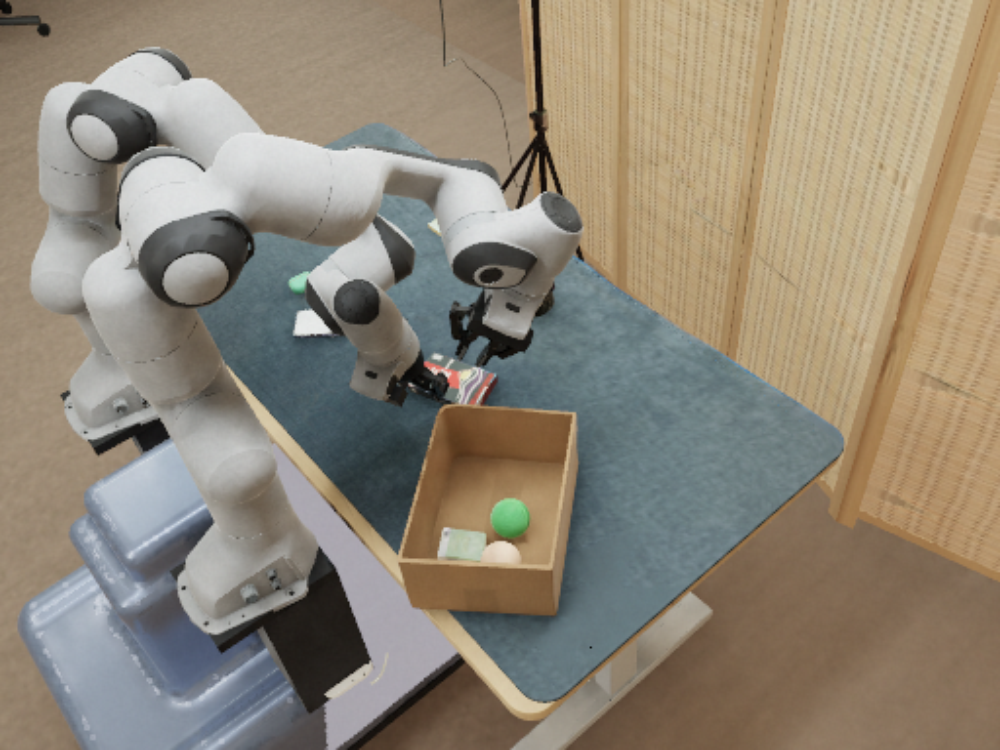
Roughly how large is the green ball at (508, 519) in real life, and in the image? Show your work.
Real size ≈ 6.4 cm
Edge pixels: (496, 532), (525, 503)
Apparent size = √((525 - 496)² + (532 - 503)²) = 41 px
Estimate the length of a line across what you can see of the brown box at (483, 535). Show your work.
Real size ≈ 32.7 cm
Edge pixels: (473, 611), (502, 406)
Apparent size = √((502 - 473)² + (611 - 406)²) = 207 px
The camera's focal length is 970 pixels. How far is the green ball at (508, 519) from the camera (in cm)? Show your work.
Distance from the camera = focal length × real size / apparent size = 970 × 6.4 / 41 = 151.4 cm
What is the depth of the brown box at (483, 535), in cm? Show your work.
Distance from the camera = focal length × real size / apparent size = 970 × 32.7 / 207 = 153.2 cm
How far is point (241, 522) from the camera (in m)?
1.382
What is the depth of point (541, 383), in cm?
178.2
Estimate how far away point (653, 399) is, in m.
1.735
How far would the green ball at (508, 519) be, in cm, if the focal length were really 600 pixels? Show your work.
Distance from the camera = focal length × real size / apparent size = 600 × 6.4 / 41 = 93.7 cm
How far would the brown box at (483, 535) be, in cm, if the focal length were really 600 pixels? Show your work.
Distance from the camera = focal length × real size / apparent size = 600 × 32.7 / 207 = 94.8 cm
